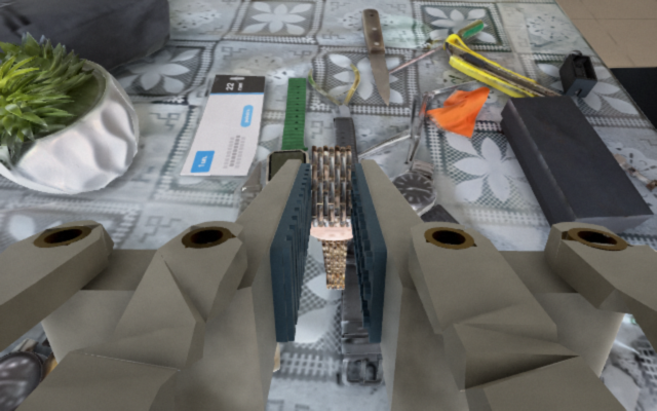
Q: Estimate the distance from the camera to the yellow utility knife at pixel [472, 69].
(a) 132.5 cm (b) 74.2 cm (c) 41.5 cm (d) 236.6 cm
A: (c)
Q: What depth would a depth sensor at the camera report for pixel [29, 154]?
(a) 77.1 cm (b) 132.8 cm (c) 44.8 cm (d) 26.0 cm
A: (d)
Q: How much distance lies between the white card at pixel [224, 127] and the white pot at pixel [58, 125], point to point?
(a) 7.3 cm (b) 14.9 cm (c) 61.9 cm (d) 30.4 cm
A: (b)
Q: At what distance from the camera does the gold watch at pixel [326, 206] appear?
(a) 10.1 cm (b) 4.7 cm (c) 6.9 cm (d) 3.2 cm
A: (a)
Q: Answer this for the image: the black box at pixel [562, 171] closer to the camera than the white card at pixel [224, 127]?
(a) Yes (b) No
A: (a)
